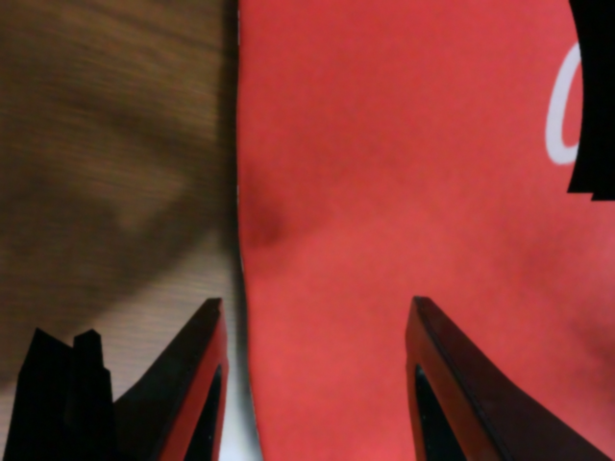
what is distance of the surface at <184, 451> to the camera 3.0 in.
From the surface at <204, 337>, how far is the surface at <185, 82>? 3.2 in.
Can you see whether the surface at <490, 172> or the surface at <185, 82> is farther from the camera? The surface at <490, 172>.
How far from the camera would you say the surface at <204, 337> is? 3.7 in.
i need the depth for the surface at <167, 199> 5.5 in.
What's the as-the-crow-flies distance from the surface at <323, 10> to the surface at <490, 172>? 3.0 in.
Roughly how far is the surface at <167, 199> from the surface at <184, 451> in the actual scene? 3.1 in.
